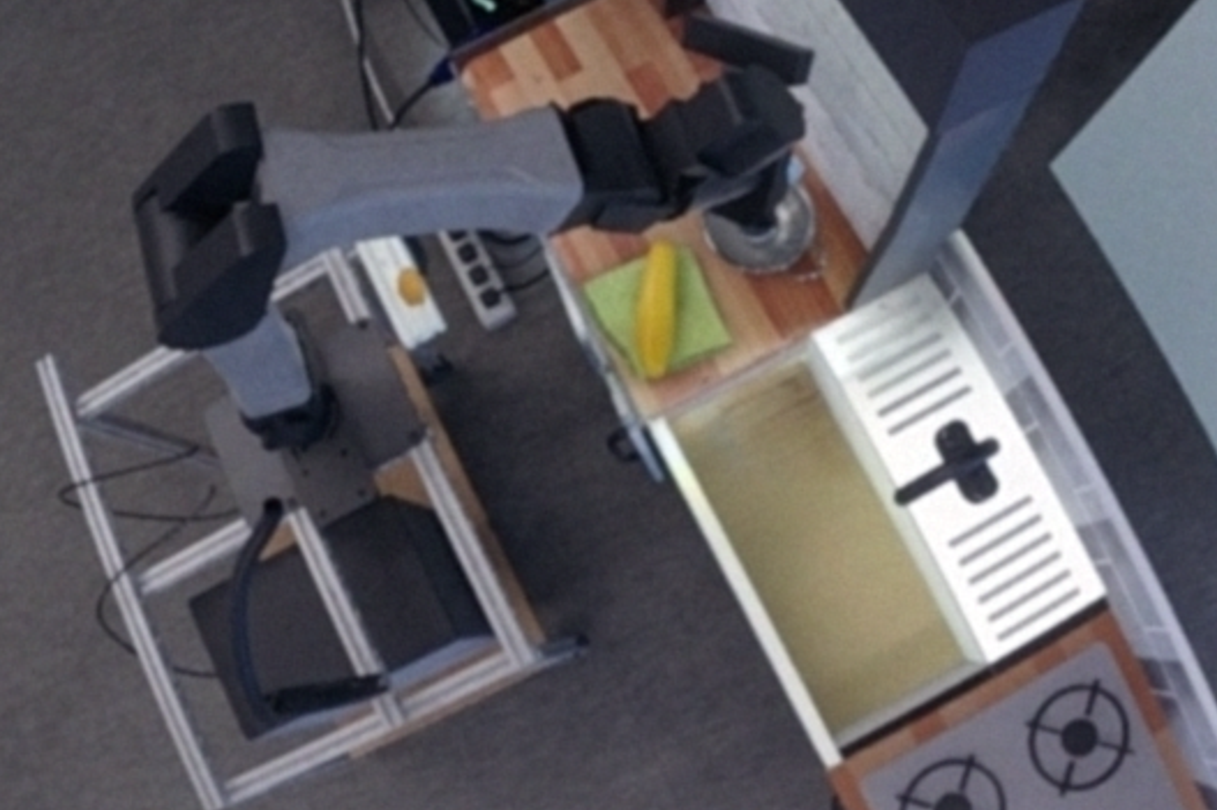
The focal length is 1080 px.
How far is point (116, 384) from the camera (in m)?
1.02
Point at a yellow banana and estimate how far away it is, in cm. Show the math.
Location: (656, 275)
Edge pixels: (654, 245), (654, 375)
Span in pixels = 375 - 245 = 130 px
True span: about 11.3 cm
Depth = focal length * true span / span in pixels = 1080 * 11.3 / 130 = 93.9 cm
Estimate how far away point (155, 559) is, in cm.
149.9
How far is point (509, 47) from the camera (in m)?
0.99
